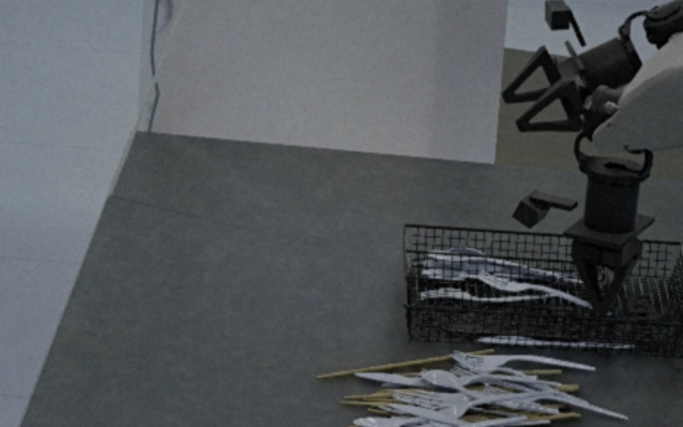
Query: 20 feet — is point x=181, y=376 closer than that to the camera?
a) Yes
b) No
Result: a
Query: Estimate the camera's range to the black wire cutlery basket at x=453, y=310.
a) 37 feet
b) 13 feet
c) 22 feet
d) 8 feet
Result: b
Query: How far is the black wire cutlery basket at x=453, y=310 from point x=664, y=198?
a) 2 feet
b) 1 foot
Result: a
